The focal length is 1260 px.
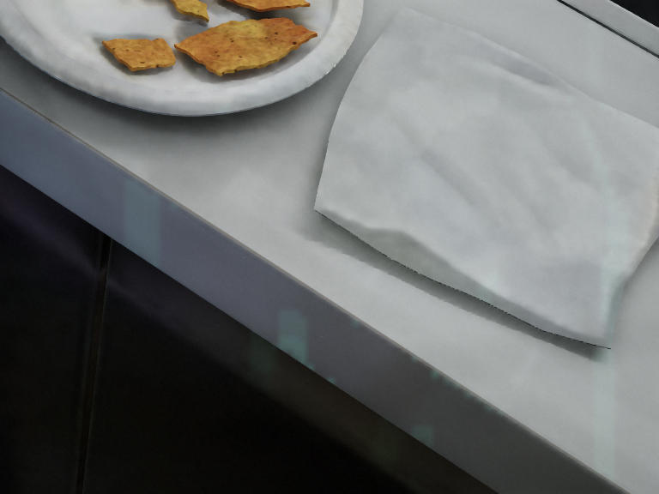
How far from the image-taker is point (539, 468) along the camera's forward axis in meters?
0.419

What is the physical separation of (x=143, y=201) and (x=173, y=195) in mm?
14

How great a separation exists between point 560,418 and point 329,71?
15.5 cm

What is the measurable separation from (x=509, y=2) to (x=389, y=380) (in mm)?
196

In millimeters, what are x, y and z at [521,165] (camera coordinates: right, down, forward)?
(73, -31, 478)

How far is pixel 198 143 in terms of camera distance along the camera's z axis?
457 millimetres

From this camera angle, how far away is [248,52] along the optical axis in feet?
1.558

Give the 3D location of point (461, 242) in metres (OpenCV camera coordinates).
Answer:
(0.047, -0.002, 0.446)

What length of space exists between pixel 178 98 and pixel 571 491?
7.53 inches

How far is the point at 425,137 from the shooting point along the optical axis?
18.64 inches

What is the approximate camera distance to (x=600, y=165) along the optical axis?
0.486m

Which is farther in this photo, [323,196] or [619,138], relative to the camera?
[619,138]

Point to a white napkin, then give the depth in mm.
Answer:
[496,148], 480 mm

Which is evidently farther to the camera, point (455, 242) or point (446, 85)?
point (446, 85)

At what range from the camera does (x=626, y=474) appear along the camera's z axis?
40.7 cm

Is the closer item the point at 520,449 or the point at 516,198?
the point at 520,449

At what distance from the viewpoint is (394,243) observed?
0.441 meters

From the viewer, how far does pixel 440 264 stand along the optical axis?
1.441 feet
